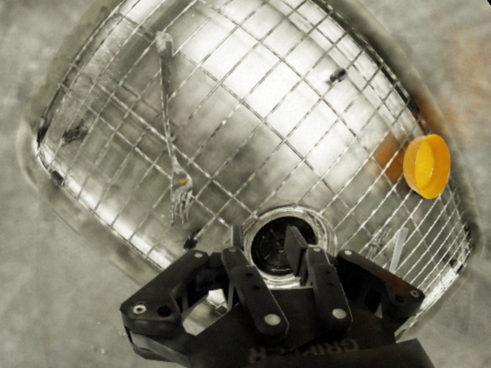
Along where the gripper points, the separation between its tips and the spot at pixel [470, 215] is 2.1 in.
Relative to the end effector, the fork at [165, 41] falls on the left.
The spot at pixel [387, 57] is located 9.7 in from the end effector's fingertips.
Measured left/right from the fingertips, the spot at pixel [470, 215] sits 15.1 in to the right.
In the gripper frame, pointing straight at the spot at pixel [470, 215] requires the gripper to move down.
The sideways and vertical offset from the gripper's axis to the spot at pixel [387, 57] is 6.2 in to the right and 7.1 in up.
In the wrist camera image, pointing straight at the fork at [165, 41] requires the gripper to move up.
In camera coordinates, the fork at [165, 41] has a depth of 7.0 in.
